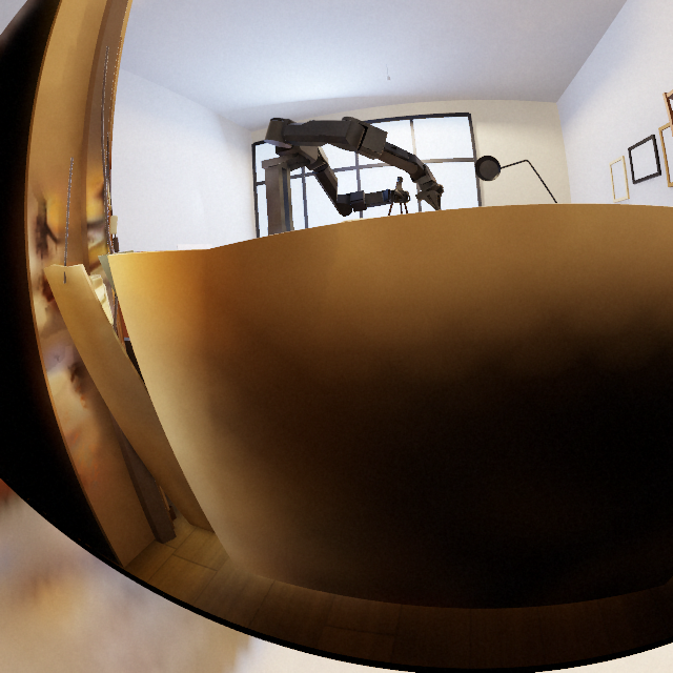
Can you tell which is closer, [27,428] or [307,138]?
[27,428]

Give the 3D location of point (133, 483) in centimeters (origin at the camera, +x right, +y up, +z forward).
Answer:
(-54.1, -39.0, 76.1)

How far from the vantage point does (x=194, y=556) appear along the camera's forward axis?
0.765m

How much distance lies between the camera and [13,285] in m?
0.556

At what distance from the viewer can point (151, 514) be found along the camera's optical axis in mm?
778

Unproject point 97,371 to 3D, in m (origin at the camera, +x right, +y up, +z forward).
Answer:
(-0.502, -0.074, 0.610)

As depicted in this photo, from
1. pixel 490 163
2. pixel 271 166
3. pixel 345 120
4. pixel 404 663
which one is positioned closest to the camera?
pixel 404 663

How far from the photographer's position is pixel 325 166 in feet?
5.443

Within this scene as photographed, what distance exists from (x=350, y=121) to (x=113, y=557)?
60.16 inches

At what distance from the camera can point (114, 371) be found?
1.914ft

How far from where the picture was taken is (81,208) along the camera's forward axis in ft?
2.012

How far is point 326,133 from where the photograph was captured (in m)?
1.077

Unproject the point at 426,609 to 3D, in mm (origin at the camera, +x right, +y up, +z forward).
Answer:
(198, -601, 585)

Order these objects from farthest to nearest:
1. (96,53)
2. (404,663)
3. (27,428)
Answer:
1. (27,428)
2. (96,53)
3. (404,663)

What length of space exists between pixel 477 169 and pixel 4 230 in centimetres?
215.1

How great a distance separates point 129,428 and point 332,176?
1.555 metres

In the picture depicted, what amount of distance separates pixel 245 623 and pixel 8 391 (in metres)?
0.893

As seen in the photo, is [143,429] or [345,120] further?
[345,120]

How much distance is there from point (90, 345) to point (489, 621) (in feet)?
3.293

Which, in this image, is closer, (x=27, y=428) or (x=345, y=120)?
(x=27, y=428)

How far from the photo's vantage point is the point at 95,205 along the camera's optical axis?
621mm

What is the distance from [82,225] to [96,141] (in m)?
0.205

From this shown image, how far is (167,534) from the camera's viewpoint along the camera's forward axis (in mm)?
812
